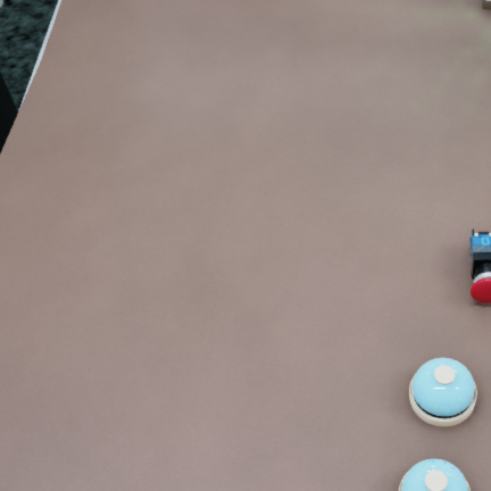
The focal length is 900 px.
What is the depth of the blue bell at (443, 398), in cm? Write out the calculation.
Physical size ≈ 6.4 cm
Opposite edges: (443, 358), (443, 426)
Apparent size = 426 − 358 = 68 px
Distance = focal length × physical size / apparent size = 900 × 6.4 / 68 = 84.7 cm
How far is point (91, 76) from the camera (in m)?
1.187
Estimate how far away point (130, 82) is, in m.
1.178
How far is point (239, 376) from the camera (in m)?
0.906
